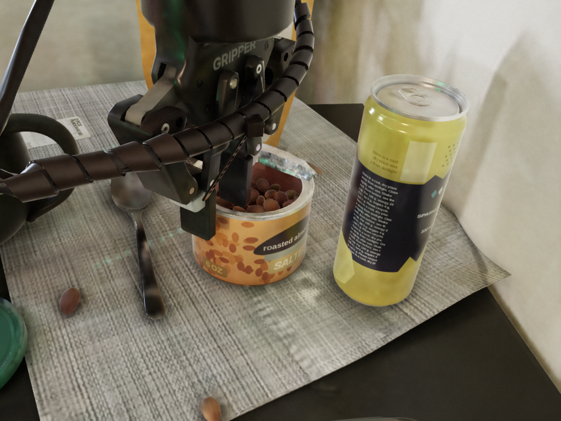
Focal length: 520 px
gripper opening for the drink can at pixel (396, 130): 55 millimeters
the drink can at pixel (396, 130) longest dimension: 149 millimeters
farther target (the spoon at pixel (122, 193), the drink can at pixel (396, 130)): the spoon
